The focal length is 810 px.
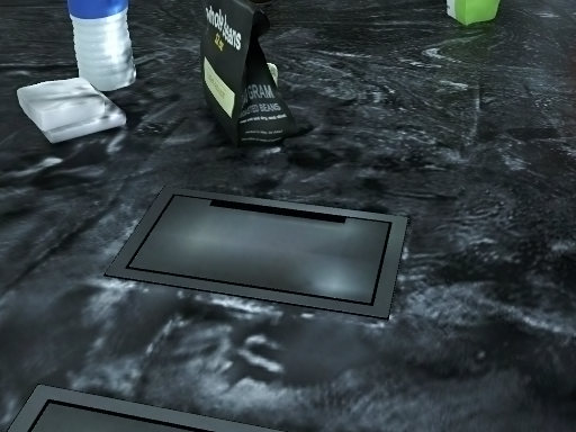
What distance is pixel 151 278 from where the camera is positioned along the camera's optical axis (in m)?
0.625

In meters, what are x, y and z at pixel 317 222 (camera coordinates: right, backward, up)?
(0.025, -0.687, -0.005)

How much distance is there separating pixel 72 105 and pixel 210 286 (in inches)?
11.70

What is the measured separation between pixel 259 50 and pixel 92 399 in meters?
0.369

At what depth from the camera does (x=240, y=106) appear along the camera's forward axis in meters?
0.756

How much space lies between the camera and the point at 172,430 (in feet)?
1.639

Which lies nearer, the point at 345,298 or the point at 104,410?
the point at 104,410

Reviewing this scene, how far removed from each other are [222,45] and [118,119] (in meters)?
0.141

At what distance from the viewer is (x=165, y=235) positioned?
0.672 metres

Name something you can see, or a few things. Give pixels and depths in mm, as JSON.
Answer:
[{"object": "table flap lid", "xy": [311, 260], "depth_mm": 643}, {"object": "white rectangular block", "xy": [69, 114], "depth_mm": 809}]

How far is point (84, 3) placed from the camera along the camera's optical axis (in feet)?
2.771

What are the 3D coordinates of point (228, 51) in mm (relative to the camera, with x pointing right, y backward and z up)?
(-56, -761, 156)

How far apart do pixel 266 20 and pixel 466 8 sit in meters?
0.433

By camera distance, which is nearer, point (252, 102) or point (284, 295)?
point (284, 295)

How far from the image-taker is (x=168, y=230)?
2.228 feet

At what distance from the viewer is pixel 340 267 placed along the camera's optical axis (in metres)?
0.635

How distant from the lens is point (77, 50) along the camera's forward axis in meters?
0.890

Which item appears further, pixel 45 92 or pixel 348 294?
pixel 45 92
